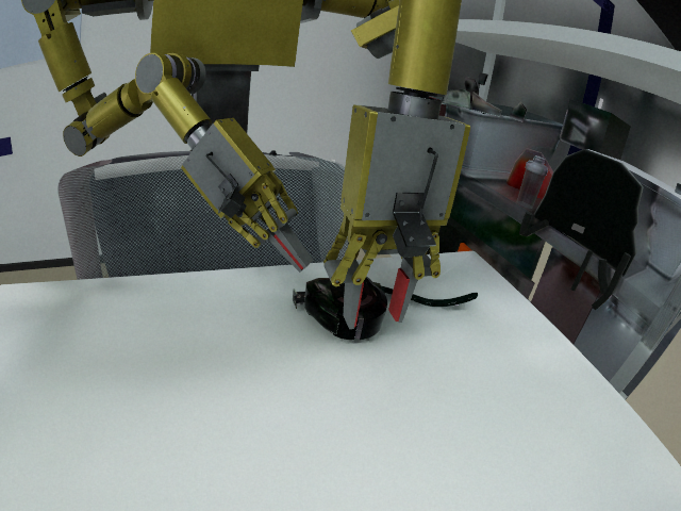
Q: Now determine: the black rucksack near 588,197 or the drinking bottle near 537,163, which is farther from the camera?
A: The drinking bottle
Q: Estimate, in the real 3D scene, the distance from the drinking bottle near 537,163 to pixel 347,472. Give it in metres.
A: 1.124 meters
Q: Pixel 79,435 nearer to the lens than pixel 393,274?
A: Yes
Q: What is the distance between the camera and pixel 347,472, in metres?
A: 0.267 meters
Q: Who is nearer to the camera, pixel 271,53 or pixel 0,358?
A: Pixel 0,358
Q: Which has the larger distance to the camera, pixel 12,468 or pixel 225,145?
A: Pixel 225,145
